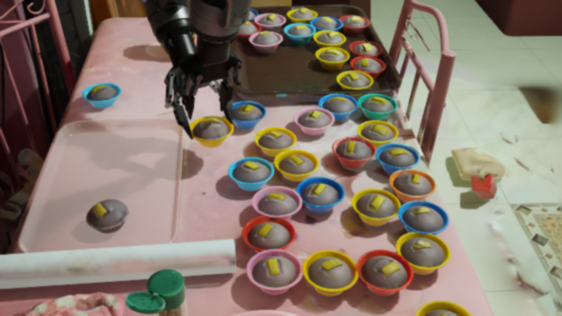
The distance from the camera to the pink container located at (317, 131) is 1.16m.
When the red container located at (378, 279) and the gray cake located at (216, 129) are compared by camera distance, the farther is the gray cake.
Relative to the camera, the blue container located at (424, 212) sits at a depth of 0.95m.
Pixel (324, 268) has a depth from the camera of 0.85m.
